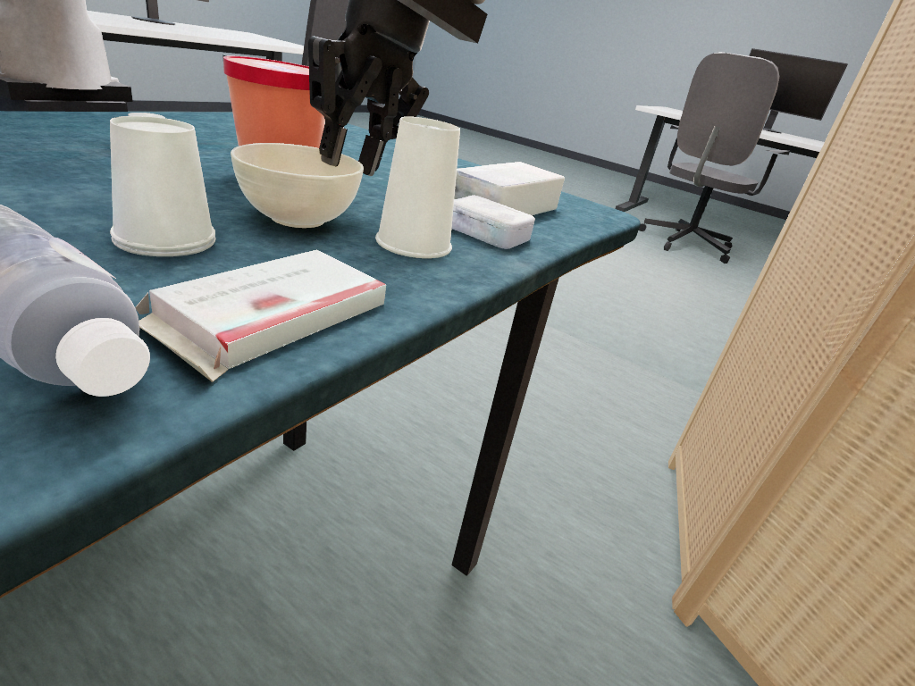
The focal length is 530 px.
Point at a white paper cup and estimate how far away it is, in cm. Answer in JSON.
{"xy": [163, 202], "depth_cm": 39.2}
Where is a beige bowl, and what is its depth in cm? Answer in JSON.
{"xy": [314, 202], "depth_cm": 47.2}
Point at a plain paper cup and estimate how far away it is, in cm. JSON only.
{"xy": [205, 245], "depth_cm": 43.1}
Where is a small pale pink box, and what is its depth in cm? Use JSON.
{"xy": [475, 210], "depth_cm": 56.6}
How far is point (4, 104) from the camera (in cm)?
81.3
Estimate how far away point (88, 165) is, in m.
0.562
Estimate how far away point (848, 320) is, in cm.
78.9
